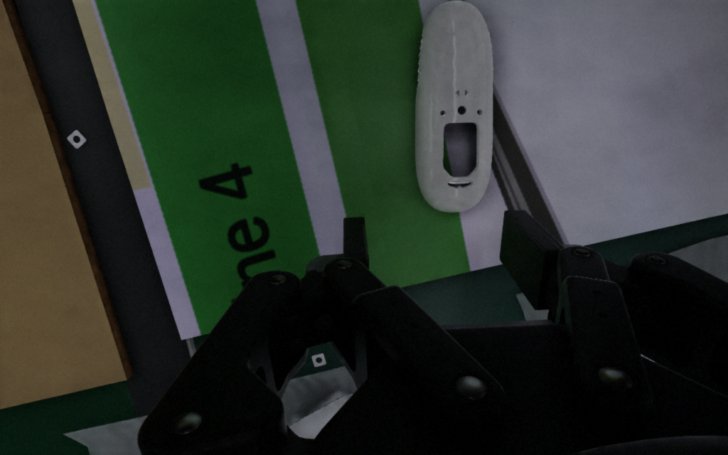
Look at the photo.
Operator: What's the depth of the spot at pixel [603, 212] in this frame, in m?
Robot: 0.222 m, roughly.
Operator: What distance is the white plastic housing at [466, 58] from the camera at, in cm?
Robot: Close to 19.0 cm.
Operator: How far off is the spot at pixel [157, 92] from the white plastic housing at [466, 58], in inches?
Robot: About 5.7 in, straight-line.
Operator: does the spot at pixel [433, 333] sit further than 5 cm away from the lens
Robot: Yes
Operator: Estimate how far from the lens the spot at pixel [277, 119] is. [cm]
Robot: The camera is 20.7 cm from the spot at pixel [277, 119].
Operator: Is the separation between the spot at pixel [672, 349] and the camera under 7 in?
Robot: Yes
